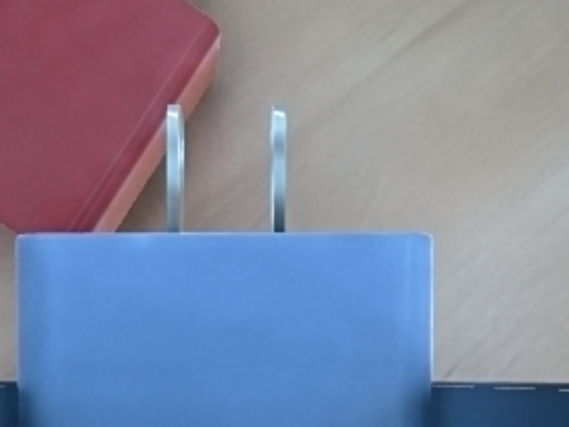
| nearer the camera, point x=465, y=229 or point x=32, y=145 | point x=32, y=145 |
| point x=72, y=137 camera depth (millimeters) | 120 |
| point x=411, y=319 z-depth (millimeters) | 68 |
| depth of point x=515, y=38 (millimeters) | 169 |
